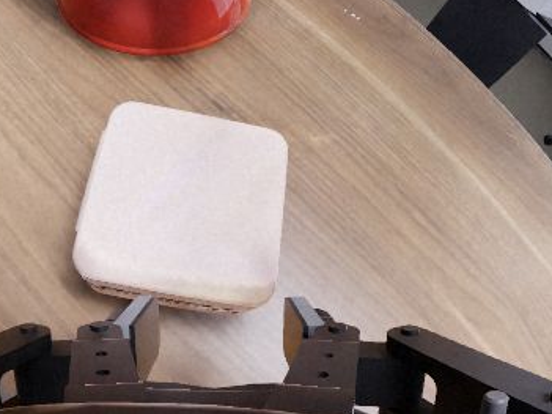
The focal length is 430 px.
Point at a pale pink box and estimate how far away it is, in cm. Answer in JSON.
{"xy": [198, 249], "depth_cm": 19.7}
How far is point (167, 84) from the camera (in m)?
0.289
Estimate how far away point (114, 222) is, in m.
0.194
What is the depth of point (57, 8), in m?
0.298
